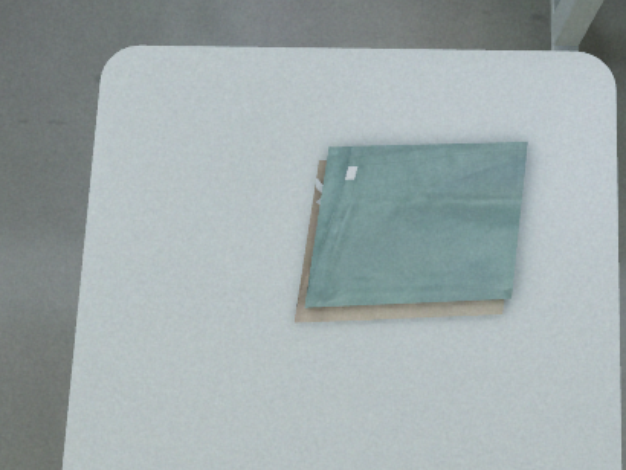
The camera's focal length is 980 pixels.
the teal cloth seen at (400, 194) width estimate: 0.221 m.
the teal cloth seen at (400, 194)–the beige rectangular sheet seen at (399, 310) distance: 0.129 m.
